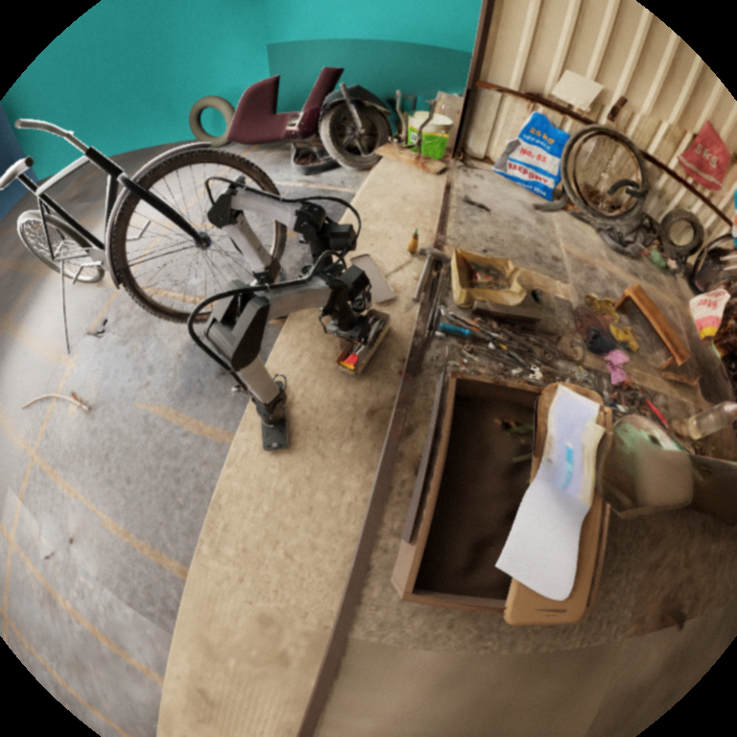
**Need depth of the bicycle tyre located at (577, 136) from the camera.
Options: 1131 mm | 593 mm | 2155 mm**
1131 mm

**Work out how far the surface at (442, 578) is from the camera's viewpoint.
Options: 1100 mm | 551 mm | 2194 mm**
551 mm

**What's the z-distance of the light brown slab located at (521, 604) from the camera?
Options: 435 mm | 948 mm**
435 mm

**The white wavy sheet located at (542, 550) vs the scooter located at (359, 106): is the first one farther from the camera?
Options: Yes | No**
No

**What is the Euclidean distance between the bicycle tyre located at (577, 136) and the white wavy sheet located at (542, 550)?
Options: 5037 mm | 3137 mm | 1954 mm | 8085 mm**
1954 mm

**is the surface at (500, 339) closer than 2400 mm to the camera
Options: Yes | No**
Yes

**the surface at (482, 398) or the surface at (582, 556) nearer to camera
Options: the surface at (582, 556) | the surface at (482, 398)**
the surface at (582, 556)

